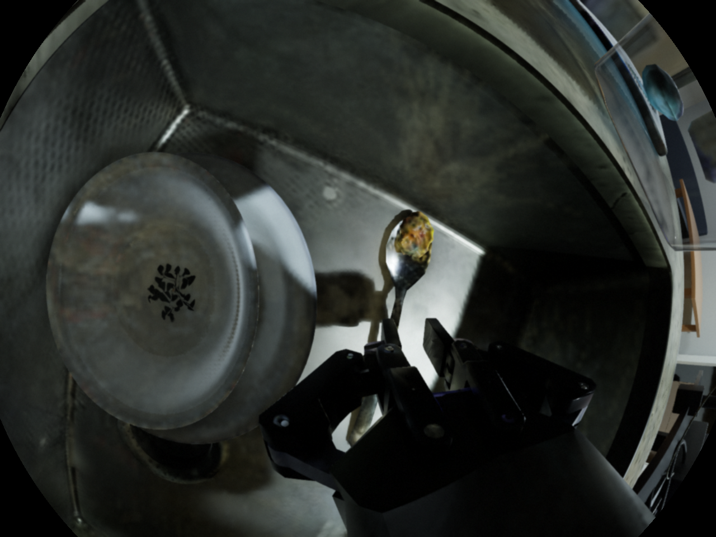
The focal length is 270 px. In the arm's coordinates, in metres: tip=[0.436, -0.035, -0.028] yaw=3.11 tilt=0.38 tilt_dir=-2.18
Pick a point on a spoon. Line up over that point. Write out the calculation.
Spoon: at (417, 234)
Where the gripper would land: (397, 328)
Error right in the picture ~ 0.018 m
Error up in the picture ~ 0.069 m
Picture right, in the arm's axes = (cos(yaw), sin(yaw)) = (cos(3.11), sin(3.11)) = (-1.000, 0.032)
Picture up, in the arm's axes = (-sin(yaw), cos(yaw)) = (-0.032, -1.000)
Move = error right * picture right + error up * picture up = 0.018 * (-1.000, 0.032) + 0.069 * (-0.032, -1.000) = (-0.020, -0.068) m
Target = tip + move = (0.436, -0.035) + (-0.020, -0.068) = (0.416, -0.103) m
Length of the move = sqrt((-0.020)**2 + (-0.068)**2) = 0.071 m
Lined up before the move (within 0.02 m)? 0.071 >= 0.02, so no
